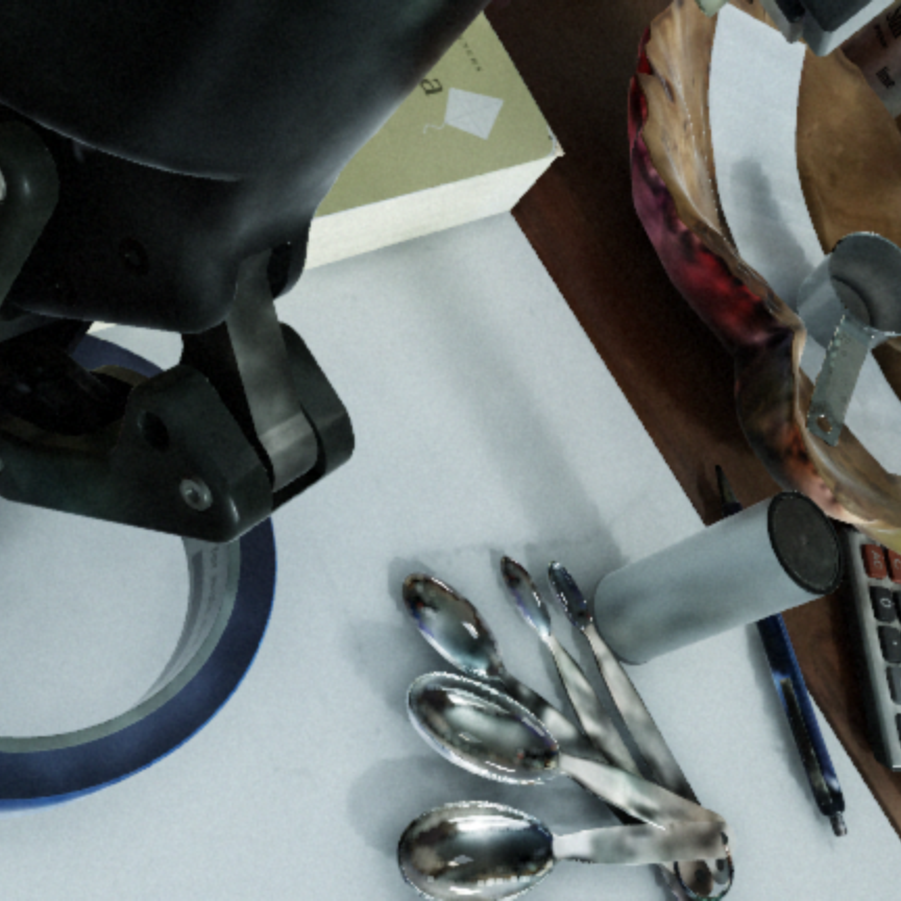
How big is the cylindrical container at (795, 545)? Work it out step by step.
Real span ≈ 8.5 cm
Opposite edges: (594, 627), (836, 530)
Span in the image = √((836 − 594)² + (627 − 530)²) = 261 px
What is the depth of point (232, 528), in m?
0.14
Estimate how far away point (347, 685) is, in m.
0.28
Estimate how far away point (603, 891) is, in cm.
30.1
